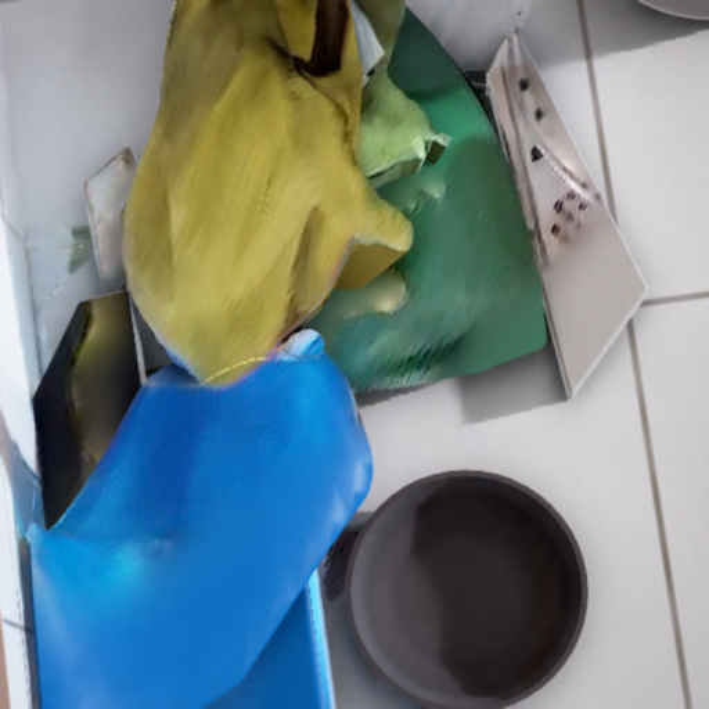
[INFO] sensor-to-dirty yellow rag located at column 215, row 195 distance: 1.15 m.
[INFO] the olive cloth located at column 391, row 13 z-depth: 1.20 m.
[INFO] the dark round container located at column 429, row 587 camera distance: 1.20 m.
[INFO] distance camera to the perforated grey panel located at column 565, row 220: 1.20 m.
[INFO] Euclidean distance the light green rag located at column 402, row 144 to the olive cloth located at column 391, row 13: 0.07 m.
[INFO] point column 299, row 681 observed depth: 1.14 m.
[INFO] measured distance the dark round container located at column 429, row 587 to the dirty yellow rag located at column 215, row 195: 0.22 m.
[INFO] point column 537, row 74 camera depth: 1.22 m.
